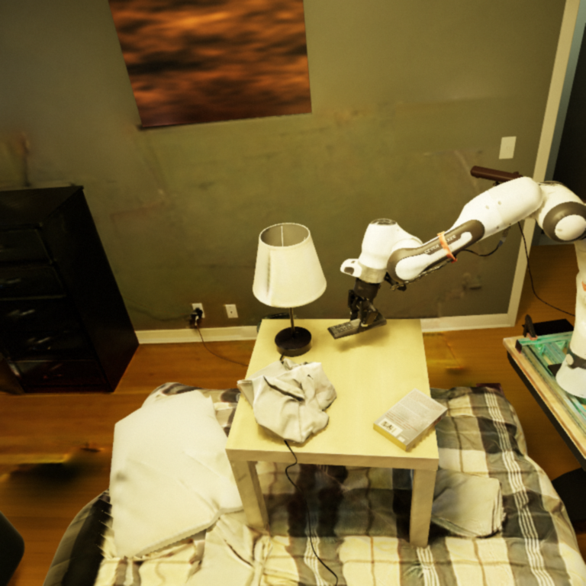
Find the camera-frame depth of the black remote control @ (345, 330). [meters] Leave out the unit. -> 1.47
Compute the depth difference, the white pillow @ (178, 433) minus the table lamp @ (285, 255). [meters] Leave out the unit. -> 0.40
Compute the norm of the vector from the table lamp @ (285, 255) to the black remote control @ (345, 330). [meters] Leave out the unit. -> 0.34
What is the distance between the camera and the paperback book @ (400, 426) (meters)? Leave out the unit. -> 1.23
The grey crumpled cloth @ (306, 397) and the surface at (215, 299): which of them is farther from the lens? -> surface at (215, 299)
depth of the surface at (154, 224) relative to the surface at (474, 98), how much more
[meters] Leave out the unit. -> 0.54
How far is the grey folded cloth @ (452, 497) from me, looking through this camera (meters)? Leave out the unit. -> 1.48
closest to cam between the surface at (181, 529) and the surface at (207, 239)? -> surface at (181, 529)
